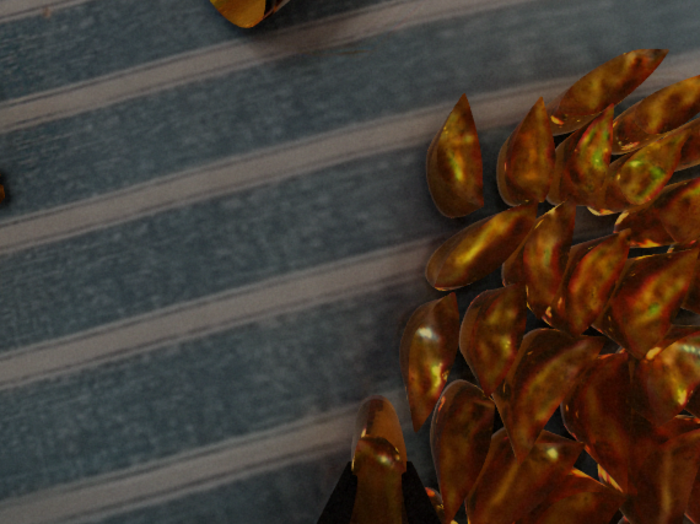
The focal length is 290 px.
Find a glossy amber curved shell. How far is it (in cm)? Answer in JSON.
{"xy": [375, 415], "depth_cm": 10.2}
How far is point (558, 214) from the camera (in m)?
0.14
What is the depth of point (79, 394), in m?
0.16
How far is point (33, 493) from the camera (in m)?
0.15
